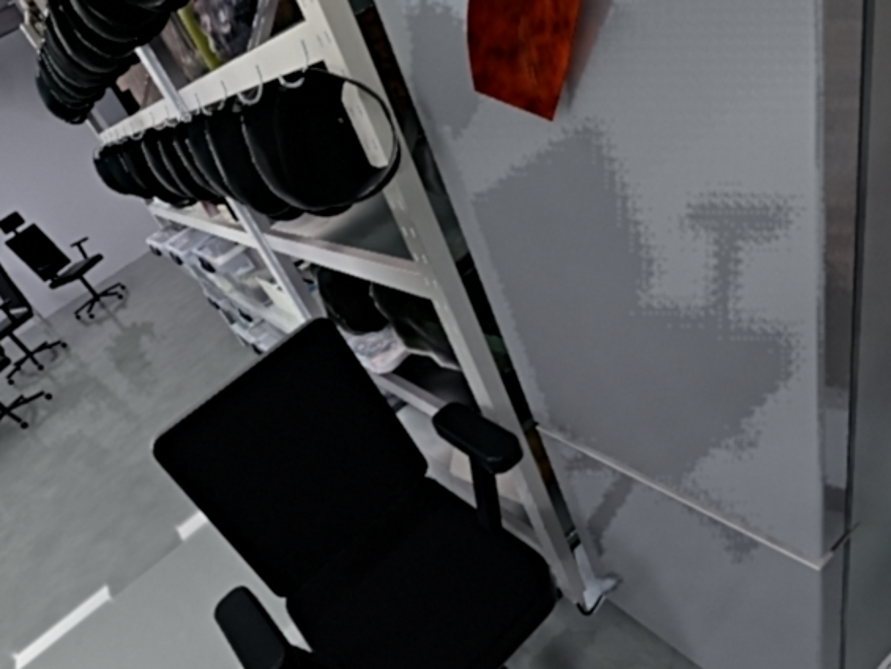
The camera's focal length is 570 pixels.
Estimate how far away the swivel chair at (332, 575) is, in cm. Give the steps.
Real span ≈ 60.1 cm
Edges: (215, 619), (501, 512)
Span in pixels = √((501 - 215)² + (619 - 512)²) = 305 px
Depth = focal length · real span / span in pixels = 570 · 60.1 / 305 = 112.3 cm
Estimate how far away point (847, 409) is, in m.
0.624
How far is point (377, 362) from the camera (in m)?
1.631
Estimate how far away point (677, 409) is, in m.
0.771
